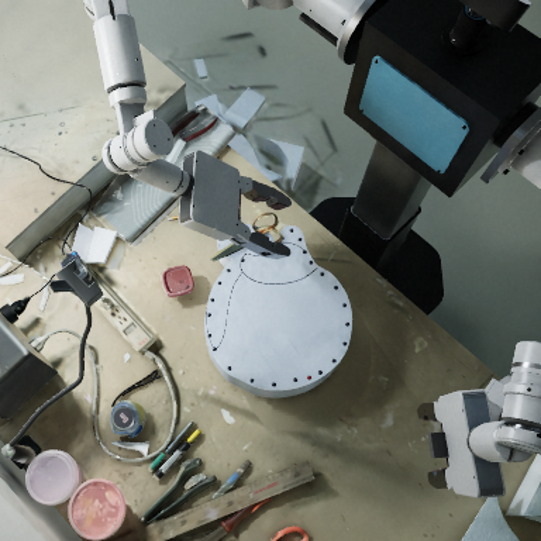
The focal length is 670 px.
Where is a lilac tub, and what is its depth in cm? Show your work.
Location: (54, 479)
Edge pixels: (32, 497), (72, 458)
Apparent size = √((72 - 32)² + (497 - 458)²) = 56 px
Real size ≈ 11.3 cm
Distance from the camera = focal length × real size / apparent size = 670 × 11.3 / 56 = 135.2 cm
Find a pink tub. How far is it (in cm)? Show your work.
Location: (90, 502)
Edge pixels: (67, 510), (125, 510)
Apparent size = 125 - 67 = 58 px
Real size ≈ 12.0 cm
Distance from the camera = focal length × real size / apparent size = 670 × 12.0 / 58 = 138.6 cm
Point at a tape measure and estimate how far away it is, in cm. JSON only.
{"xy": [127, 410], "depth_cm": 149.4}
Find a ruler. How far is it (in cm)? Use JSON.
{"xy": [188, 520], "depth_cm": 143.2}
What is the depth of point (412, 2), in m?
1.144
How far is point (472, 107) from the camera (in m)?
1.084
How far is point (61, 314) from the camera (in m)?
1.626
